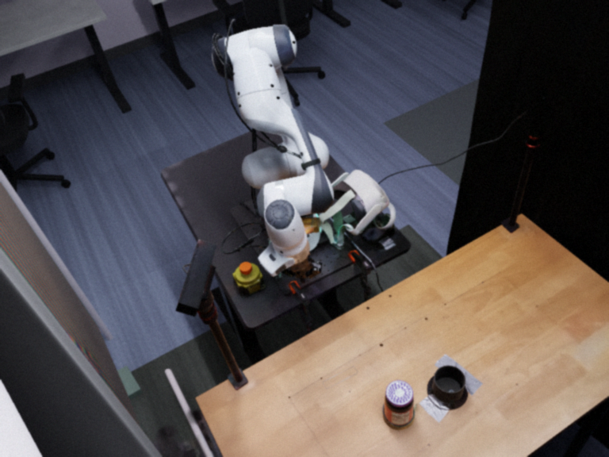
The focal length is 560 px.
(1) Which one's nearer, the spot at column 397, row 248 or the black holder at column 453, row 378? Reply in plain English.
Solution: The black holder at column 453, row 378 is nearer.
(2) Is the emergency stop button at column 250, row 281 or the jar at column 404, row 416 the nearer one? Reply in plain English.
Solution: Closer: the jar
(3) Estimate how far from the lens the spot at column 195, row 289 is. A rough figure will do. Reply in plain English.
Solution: I'd say 1.2 m.
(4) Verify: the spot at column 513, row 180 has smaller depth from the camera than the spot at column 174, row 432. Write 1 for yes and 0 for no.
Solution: 1
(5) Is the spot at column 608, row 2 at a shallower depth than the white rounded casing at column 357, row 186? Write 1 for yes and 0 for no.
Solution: 1
